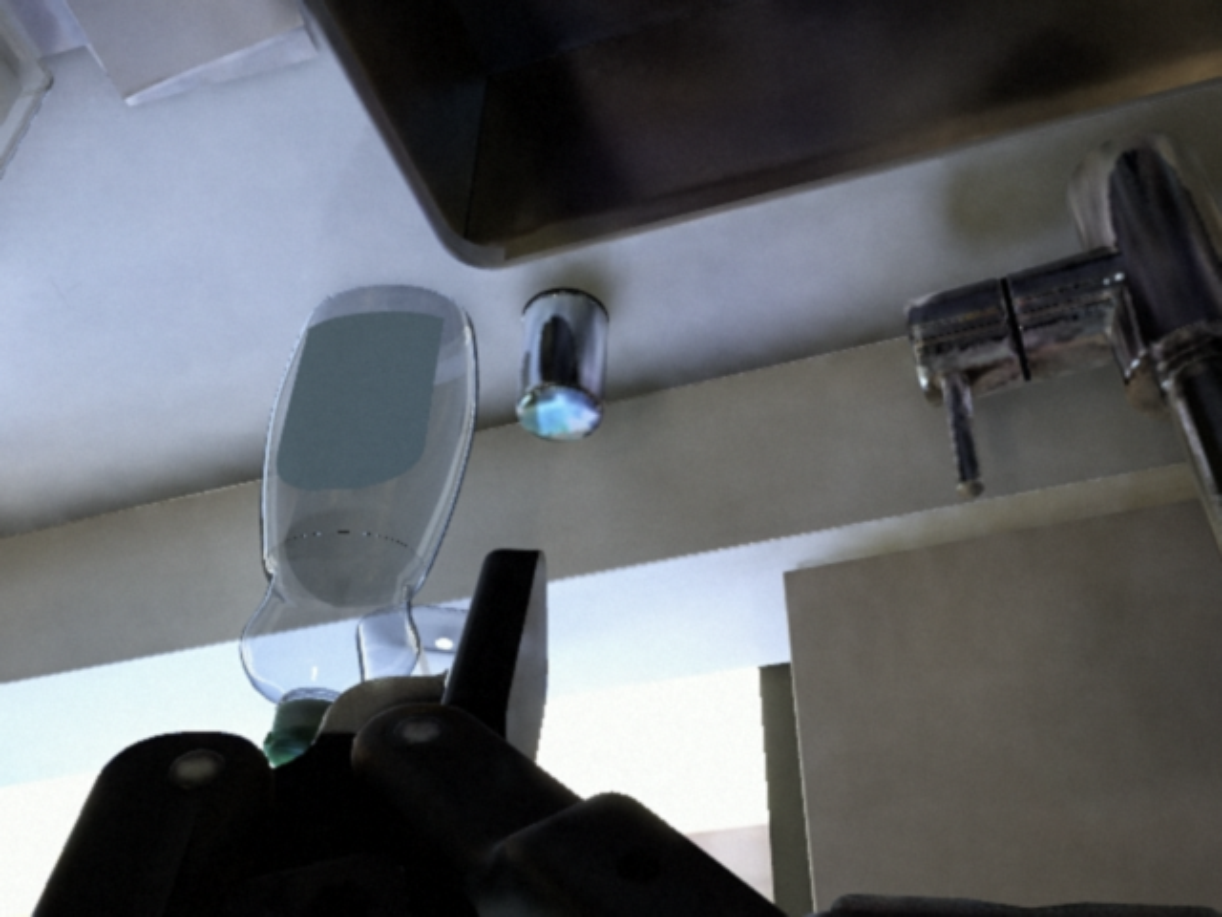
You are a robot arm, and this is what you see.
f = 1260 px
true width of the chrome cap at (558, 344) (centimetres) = 4
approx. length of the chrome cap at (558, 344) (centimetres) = 7
